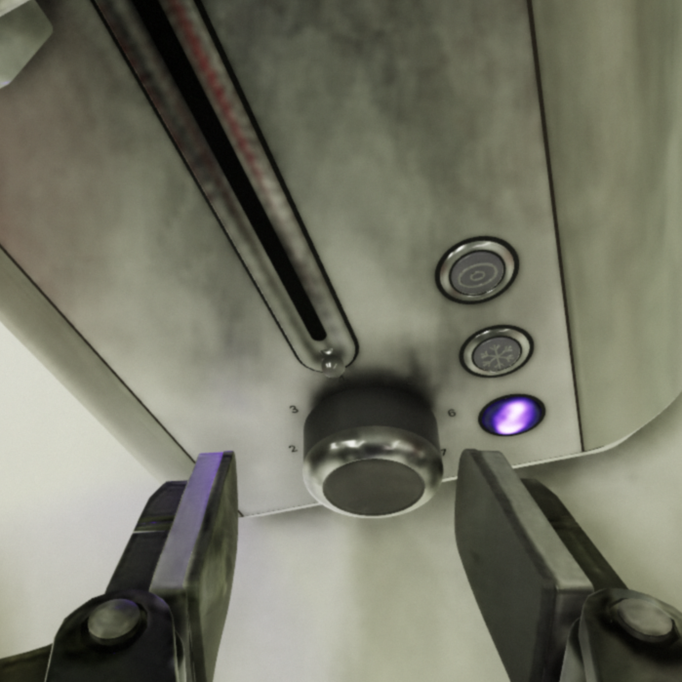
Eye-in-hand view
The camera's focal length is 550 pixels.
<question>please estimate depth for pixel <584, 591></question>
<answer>6.9 cm</answer>
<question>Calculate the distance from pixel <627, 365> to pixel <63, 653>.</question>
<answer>9.9 cm</answer>
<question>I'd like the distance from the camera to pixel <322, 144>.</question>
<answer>7.3 cm</answer>
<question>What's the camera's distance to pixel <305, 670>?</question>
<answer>13.1 cm</answer>
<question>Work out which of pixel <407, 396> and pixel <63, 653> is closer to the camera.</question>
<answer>pixel <63, 653></answer>
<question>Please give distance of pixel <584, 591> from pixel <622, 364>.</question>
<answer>4.8 cm</answer>
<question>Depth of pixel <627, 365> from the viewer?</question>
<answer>10.4 cm</answer>
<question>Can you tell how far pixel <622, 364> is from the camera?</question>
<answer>10.3 cm</answer>
